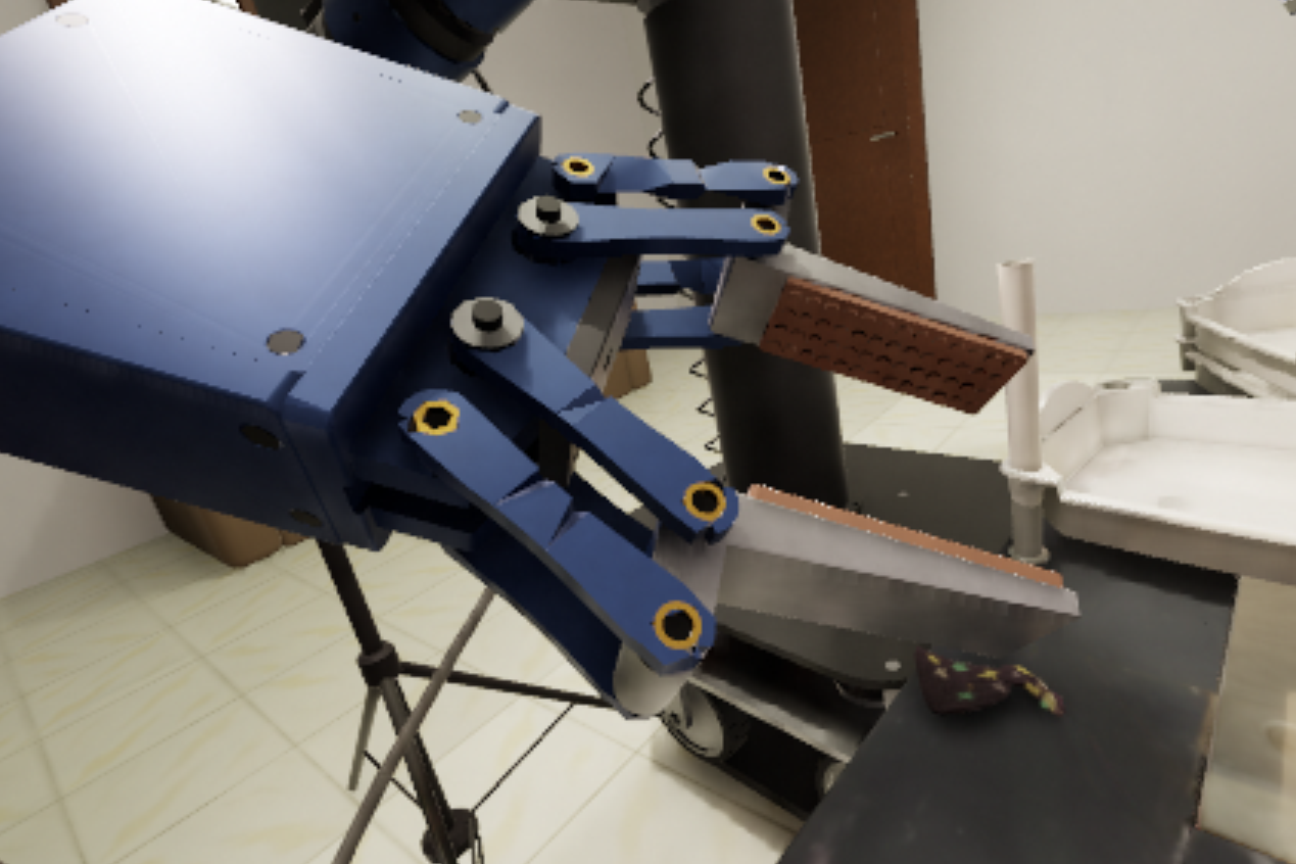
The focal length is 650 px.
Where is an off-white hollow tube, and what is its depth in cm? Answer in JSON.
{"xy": [1009, 295], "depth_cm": 52.8}
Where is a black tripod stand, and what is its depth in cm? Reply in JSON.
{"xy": [454, 831], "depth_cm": 78.9}
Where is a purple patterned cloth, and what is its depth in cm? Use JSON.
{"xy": [988, 684], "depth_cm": 44.9}
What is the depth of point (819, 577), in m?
0.10
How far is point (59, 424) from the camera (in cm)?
9.5
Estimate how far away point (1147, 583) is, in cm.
54.4
